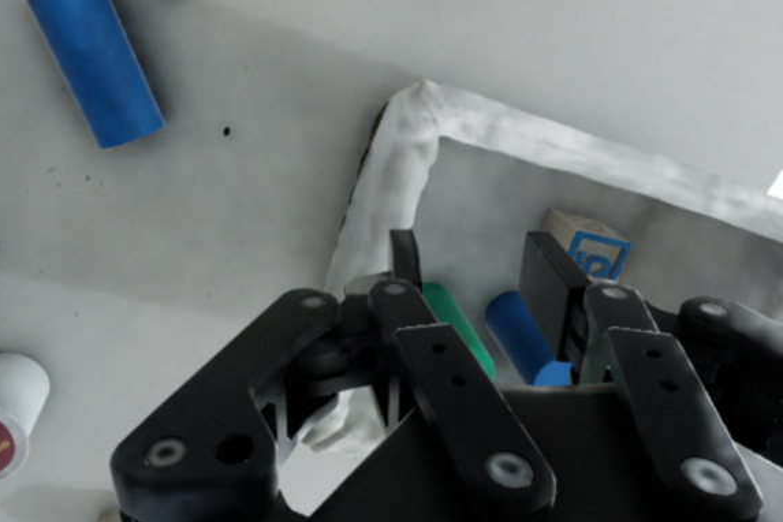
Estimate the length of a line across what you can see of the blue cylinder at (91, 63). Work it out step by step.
Real size ≈ 2.8 cm
Opposite edges: (64, 76), (130, 47)
Size in the image = √((130 − 64)² + (76 − 47)²) = 72 px
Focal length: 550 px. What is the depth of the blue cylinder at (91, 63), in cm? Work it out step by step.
Distance = focal length × real size ÷ size in the image = 550 × 2.8 ÷ 72 = 21.4 cm
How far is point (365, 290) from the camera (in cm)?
13.5
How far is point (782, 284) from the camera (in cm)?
21.5
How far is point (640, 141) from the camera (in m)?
0.276
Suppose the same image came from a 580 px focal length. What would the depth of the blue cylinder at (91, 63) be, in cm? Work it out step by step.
Distance = focal length × real size ÷ size in the image = 580 × 2.8 ÷ 72 = 22.6 cm
